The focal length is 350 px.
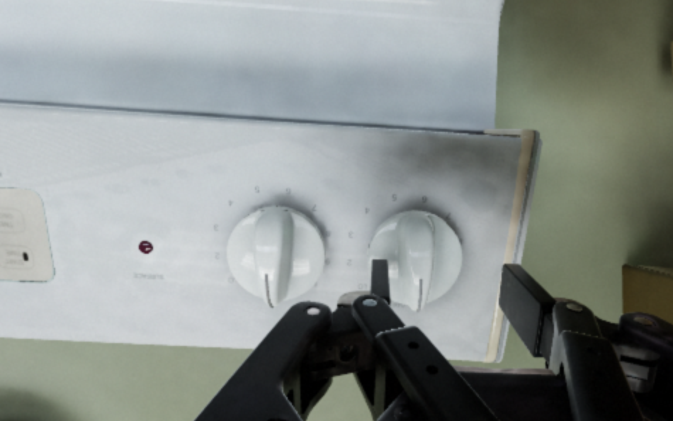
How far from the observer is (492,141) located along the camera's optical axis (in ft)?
0.555

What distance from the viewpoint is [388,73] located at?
9.12 inches

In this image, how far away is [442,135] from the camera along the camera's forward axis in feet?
0.561

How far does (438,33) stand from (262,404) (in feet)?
0.777

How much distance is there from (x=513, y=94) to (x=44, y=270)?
40.5cm

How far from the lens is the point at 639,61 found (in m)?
0.346

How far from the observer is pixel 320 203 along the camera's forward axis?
18.6 cm

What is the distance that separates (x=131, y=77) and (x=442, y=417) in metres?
0.266

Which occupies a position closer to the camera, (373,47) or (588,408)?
(588,408)

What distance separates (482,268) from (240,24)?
0.717 feet

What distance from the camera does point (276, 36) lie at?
237 mm

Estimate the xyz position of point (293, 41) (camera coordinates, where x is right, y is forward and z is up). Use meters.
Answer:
(-0.027, 0.236, 0.115)

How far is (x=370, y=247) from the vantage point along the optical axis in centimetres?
18.1

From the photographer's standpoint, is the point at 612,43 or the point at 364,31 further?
the point at 612,43

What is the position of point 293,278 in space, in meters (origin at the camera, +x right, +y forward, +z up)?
(-0.020, 0.187, -0.034)

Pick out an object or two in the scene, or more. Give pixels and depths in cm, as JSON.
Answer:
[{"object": "stove knob", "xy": [415, 282], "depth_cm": 16.4}]

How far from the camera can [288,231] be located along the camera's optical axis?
175mm

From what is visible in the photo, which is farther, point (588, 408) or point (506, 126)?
point (506, 126)
